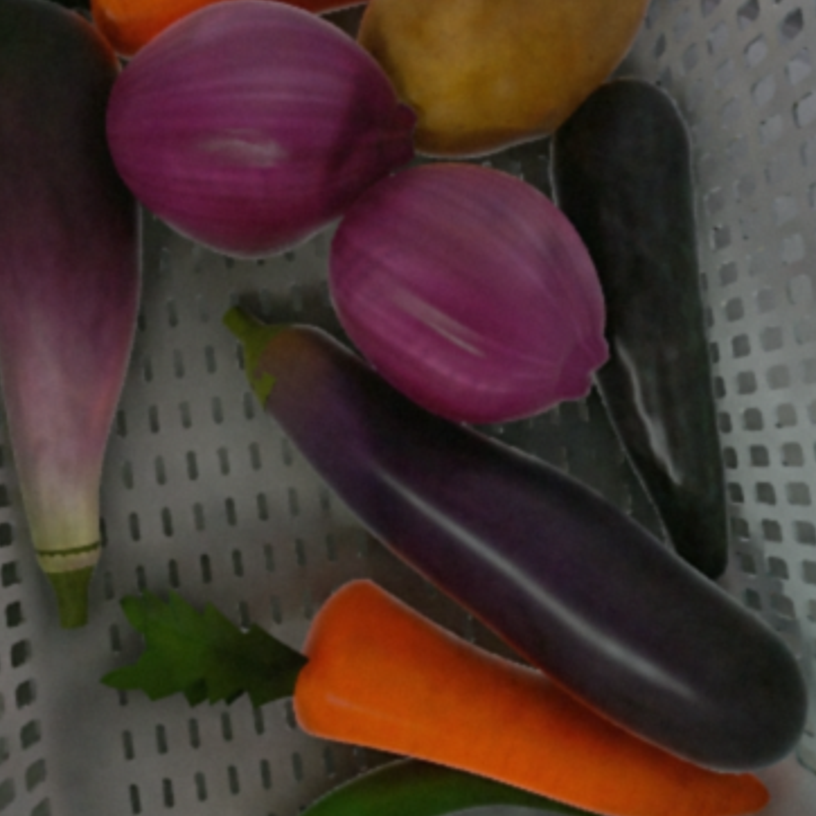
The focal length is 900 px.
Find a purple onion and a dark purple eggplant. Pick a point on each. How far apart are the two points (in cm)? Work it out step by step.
Purple onion: pixel (415, 255), depth ≈ 21.1 cm
Dark purple eggplant: pixel (612, 600), depth ≈ 22.4 cm
Difference in the image plane ≈ 9.6 cm
Depth difference = 22.4 − 21.1 = 1.3 cm
Straight-line distance = √(difference in the image plane² + depth difference²) = √(9.6² + 1.3²) = 9.7 cm
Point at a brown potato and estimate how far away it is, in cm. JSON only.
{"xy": [499, 14], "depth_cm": 22.9}
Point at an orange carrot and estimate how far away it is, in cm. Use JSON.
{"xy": [451, 704], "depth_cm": 22.8}
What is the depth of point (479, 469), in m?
0.231
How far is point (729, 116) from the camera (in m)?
0.296
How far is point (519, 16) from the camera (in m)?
0.230
